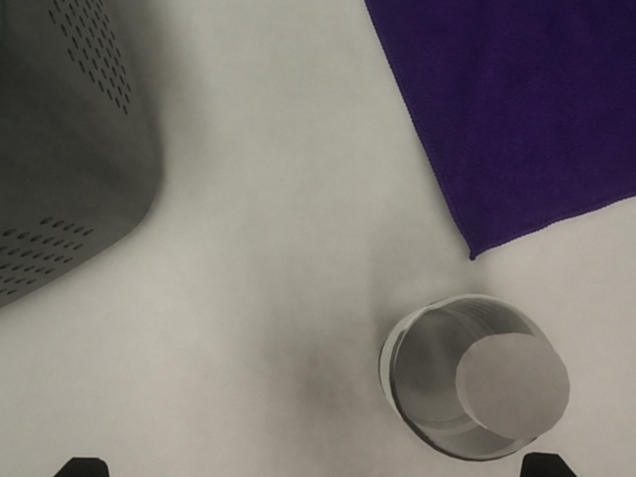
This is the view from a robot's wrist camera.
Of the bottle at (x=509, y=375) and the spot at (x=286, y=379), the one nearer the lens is the bottle at (x=509, y=375).
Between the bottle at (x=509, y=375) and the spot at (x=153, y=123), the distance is 25.7 cm.
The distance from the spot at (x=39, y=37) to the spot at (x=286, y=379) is 20.2 cm.
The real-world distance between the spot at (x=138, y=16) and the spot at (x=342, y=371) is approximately 23.4 cm.
